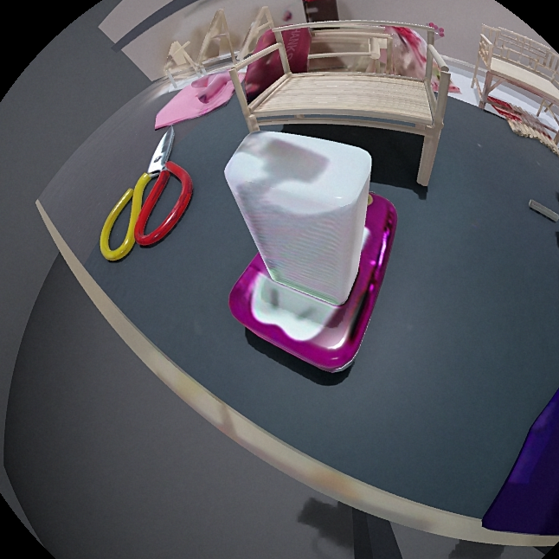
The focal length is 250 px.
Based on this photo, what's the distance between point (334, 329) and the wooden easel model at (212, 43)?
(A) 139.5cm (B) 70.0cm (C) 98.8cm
(B) 70.0cm

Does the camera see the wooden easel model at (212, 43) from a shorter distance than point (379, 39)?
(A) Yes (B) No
(B) No

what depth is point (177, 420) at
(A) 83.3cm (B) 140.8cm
(A) 83.3cm

